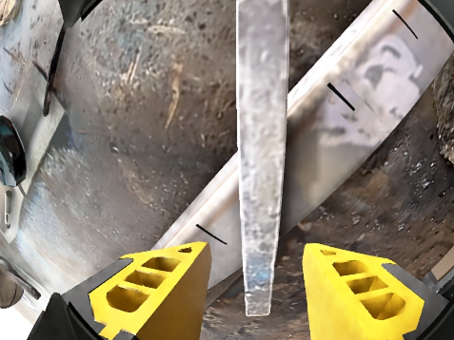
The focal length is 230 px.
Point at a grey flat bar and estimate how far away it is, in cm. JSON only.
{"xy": [265, 96], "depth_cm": 9.1}
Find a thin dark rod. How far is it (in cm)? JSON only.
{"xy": [53, 62], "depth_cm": 13.1}
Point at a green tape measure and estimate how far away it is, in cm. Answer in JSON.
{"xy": [0, 132], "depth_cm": 13.3}
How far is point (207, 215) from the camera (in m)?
0.120
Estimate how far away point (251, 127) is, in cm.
9.5
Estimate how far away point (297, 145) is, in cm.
10.6
